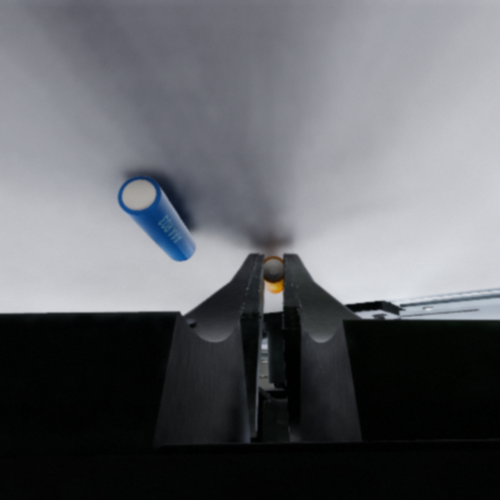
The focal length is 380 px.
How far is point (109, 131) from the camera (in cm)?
7.5
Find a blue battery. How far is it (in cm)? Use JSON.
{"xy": [159, 218], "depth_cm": 9.5}
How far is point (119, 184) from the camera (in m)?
0.097
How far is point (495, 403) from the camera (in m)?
0.031
